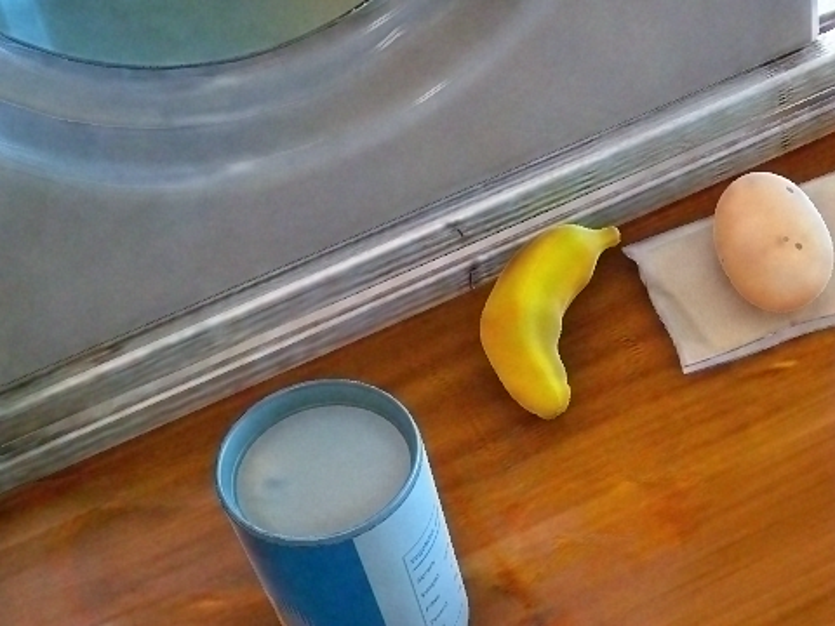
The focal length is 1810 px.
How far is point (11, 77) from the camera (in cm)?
58.6
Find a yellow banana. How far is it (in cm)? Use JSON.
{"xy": [517, 360], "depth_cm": 63.0}
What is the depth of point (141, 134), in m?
0.615
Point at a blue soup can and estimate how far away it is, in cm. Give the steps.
Pixel: (341, 545)
Endpoints: (242, 544), (436, 489)
Apparent size = sqrt((436 - 242)^2 + (544 - 489)^2) = 202 px
Physical size ≈ 5.9 cm
Depth = focal length * physical size / apparent size = 1810 * 5.9 / 202 = 52.9 cm
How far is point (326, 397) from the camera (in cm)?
55.4
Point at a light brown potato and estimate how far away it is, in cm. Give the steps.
Pixel: (759, 246)
Endpoints: (723, 270), (819, 213)
Apparent size = sqrt((819 - 723)^2 + (270 - 213)^2) = 112 px
Physical size ≈ 4.0 cm
Depth = focal length * physical size / apparent size = 1810 * 4.0 / 112 = 64.6 cm
